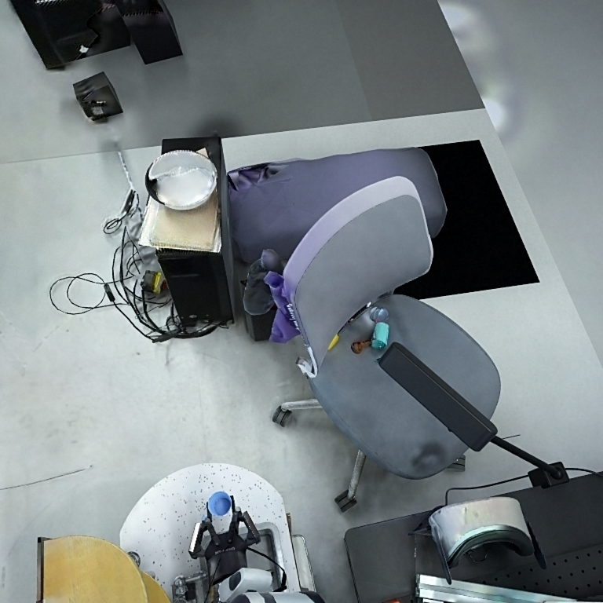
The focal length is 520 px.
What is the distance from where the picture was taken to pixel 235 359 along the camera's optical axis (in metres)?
1.99

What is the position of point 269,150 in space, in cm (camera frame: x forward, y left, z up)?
(247.2, 15.2, 72.1)

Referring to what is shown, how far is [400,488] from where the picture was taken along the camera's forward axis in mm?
1781

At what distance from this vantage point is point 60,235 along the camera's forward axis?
2.24m

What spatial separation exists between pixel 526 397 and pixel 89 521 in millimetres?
1600

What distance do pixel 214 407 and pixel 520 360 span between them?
1.18 m

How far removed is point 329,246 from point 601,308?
1.47 m

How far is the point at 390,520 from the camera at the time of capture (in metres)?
1.09

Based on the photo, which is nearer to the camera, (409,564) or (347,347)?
(409,564)

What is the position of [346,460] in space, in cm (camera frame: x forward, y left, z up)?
(182.2, -15.9, -55.9)

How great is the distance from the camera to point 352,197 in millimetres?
1212

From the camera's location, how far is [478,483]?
5.875 ft

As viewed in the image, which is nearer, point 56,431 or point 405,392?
point 405,392

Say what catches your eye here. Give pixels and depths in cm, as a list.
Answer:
- chair (336,289): 127.8 cm
- white bowl (177,182): 167.4 cm
- blue cup (216,502): 111.5 cm
- teal cup (379,338): 151.6 cm

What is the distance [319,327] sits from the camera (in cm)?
126.1

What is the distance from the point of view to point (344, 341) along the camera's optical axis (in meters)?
1.57

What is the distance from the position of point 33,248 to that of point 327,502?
5.236 ft

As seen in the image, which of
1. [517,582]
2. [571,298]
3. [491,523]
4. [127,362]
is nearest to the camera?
[491,523]
